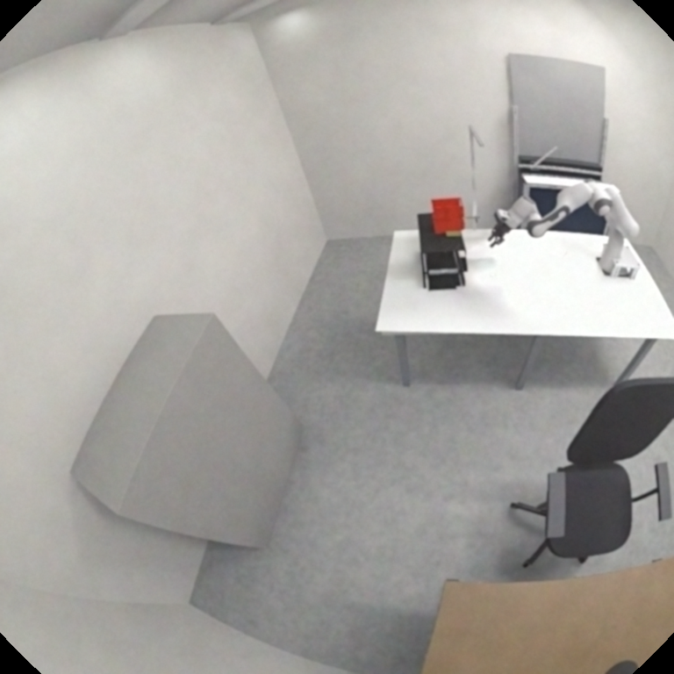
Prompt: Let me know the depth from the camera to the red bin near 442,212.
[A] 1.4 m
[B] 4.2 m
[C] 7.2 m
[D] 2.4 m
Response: A

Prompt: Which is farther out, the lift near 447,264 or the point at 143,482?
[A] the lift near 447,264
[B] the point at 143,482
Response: A

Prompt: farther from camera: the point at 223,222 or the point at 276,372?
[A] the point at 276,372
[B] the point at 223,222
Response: A

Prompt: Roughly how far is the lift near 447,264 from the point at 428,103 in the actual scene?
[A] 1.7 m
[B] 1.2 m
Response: A

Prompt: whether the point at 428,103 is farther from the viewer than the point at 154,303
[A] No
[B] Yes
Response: B

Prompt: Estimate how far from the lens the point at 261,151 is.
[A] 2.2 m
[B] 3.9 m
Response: A

